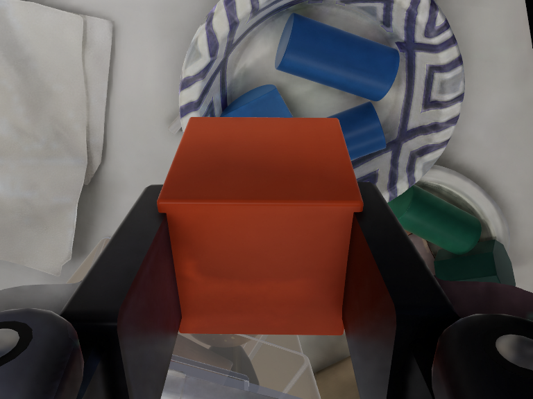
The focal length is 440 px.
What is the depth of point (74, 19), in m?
0.237
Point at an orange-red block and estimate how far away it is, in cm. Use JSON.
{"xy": [280, 195], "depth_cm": 6.2}
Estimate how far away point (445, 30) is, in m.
0.207
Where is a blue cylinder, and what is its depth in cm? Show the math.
Position in the image: (302, 57)
Opposite edges: (280, 39), (395, 77)
Apparent size = √((395 - 280)² + (77 - 39)²) = 121 px
True size ≈ 6.4 cm
Depth = focal length · true size / apparent size = 440 · 6.4 / 121 = 23.3 cm
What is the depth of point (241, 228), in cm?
6.4
